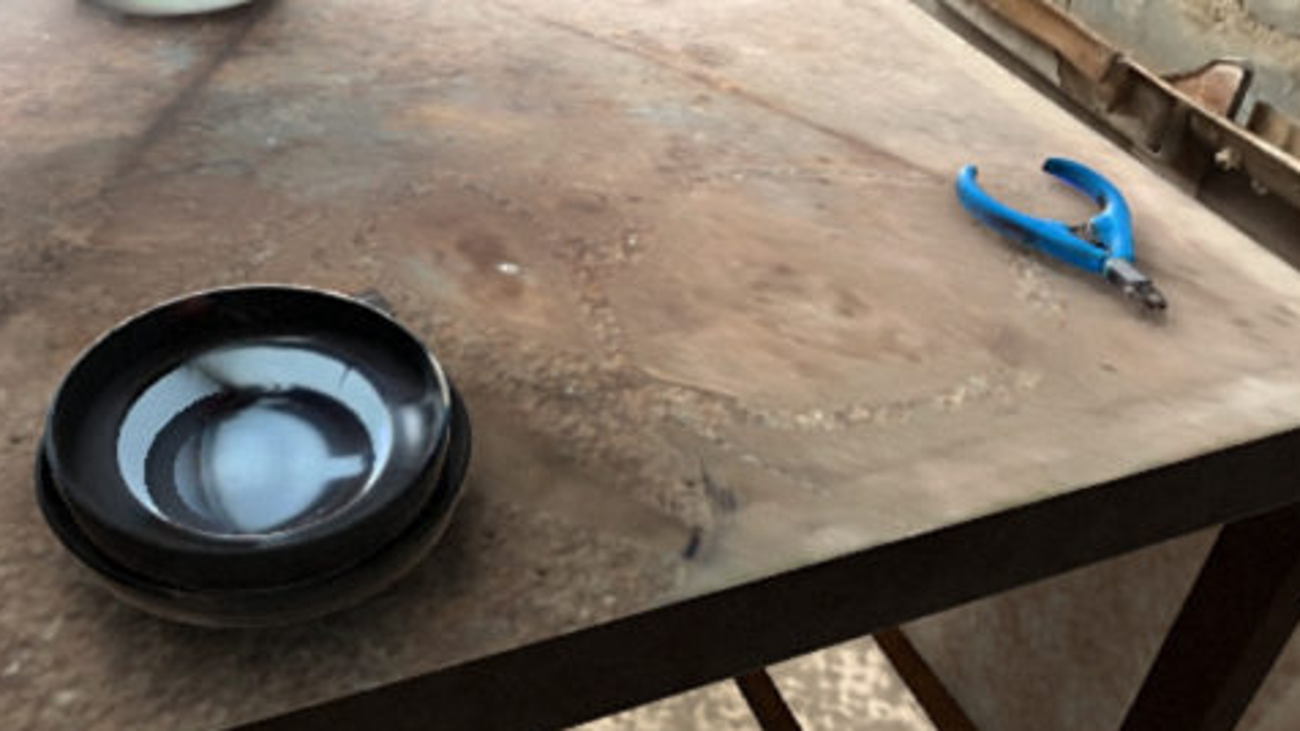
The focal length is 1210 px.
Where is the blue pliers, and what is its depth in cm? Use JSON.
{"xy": [1124, 276], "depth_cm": 44.0}
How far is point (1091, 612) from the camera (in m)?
1.12
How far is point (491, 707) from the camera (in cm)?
30.6
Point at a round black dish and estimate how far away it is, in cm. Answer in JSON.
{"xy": [317, 396], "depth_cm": 33.7}
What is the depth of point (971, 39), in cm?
119.8
